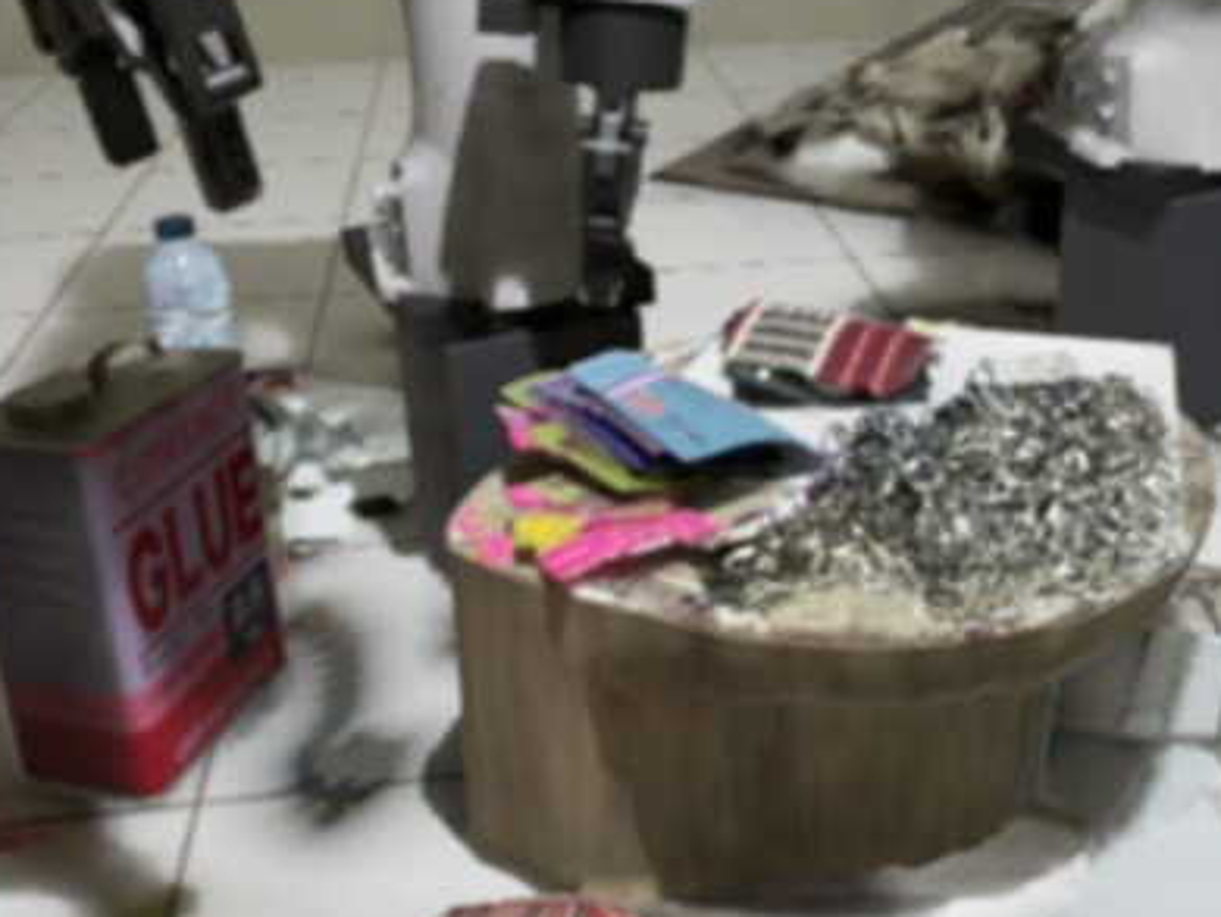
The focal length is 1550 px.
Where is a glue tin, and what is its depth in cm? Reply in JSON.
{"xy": [98, 543], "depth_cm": 84.8}
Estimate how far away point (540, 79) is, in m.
0.992
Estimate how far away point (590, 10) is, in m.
0.855
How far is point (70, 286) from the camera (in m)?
1.799
